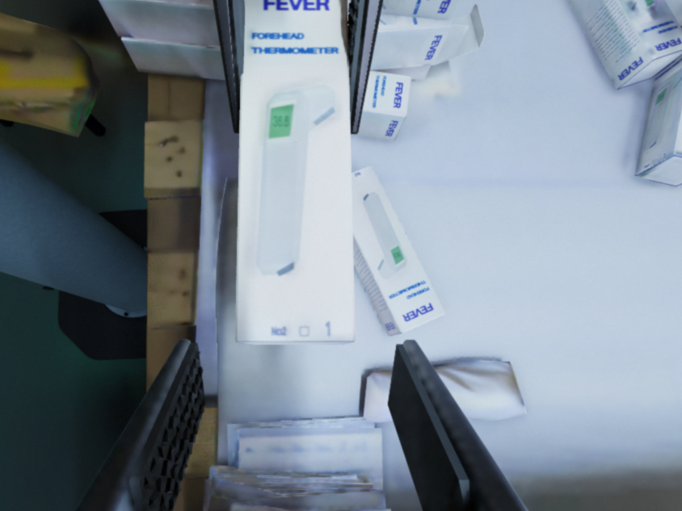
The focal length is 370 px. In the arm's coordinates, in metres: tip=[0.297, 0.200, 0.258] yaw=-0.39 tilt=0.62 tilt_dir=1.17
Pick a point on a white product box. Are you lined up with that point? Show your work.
White product box: pixel (405, 294)
Where the gripper would land if lowered vertically: (291, 364)
Error right in the picture: about 0.102 m
Error up in the picture: about 0.063 m
Picture right, in the arm's axes = (cos(yaw), sin(yaw)) = (cos(-0.39), sin(-0.39)) = (0.925, -0.380)
Picture up, in the arm's axes = (-sin(yaw), cos(yaw)) = (0.380, 0.925)
Move = error right * picture right + error up * picture up = 0.102 * (0.925, -0.380) + 0.063 * (0.380, 0.925) = (0.118, 0.020) m
Goal = tip + move = (0.297, 0.200) + (0.118, 0.020) = (0.415, 0.220) m
Length of the move = sqrt(0.118^2 + 0.020^2) = 0.120 m
Lined up (within 0.02 m)? 0.120 >= 0.02, so no
